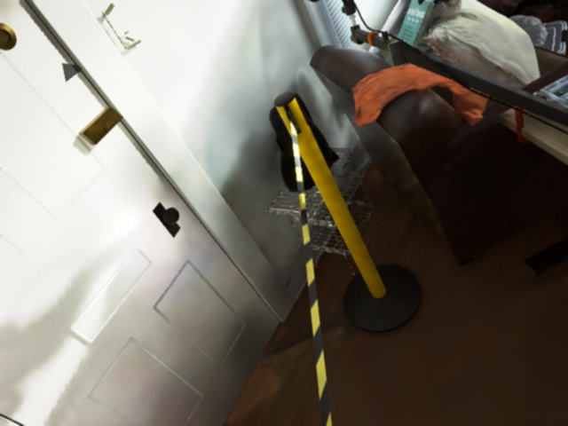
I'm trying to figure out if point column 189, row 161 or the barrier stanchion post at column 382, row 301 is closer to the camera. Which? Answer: point column 189, row 161
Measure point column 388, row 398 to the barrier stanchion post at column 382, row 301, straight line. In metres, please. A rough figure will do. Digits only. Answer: 0.4
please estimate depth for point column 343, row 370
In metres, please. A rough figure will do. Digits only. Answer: 1.7
